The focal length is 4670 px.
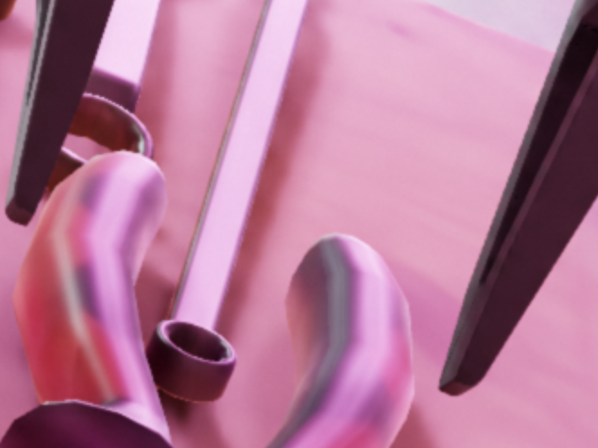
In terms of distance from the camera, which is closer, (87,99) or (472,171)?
(87,99)

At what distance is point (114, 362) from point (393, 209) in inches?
5.48

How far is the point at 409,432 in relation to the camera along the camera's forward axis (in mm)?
694

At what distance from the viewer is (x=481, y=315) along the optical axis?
629 millimetres

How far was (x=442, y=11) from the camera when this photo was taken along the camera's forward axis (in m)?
0.86

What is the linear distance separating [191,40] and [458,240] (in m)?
0.06

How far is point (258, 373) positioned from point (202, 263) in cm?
2.3

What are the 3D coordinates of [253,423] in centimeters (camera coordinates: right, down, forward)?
(-0.7, 2.9, 67.6)

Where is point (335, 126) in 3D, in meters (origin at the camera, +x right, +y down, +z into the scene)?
(0.006, -0.016, 0.788)

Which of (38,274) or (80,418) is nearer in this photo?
(80,418)

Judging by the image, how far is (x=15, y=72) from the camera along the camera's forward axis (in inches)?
29.74

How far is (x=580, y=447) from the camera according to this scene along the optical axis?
2.340ft

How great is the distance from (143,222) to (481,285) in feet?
0.21

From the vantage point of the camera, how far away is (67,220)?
0.67 m

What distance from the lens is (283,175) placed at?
0.76 meters

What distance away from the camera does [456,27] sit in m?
0.85

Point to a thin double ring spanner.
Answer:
(191,342)

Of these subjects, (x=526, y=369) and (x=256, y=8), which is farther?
(x=256, y=8)
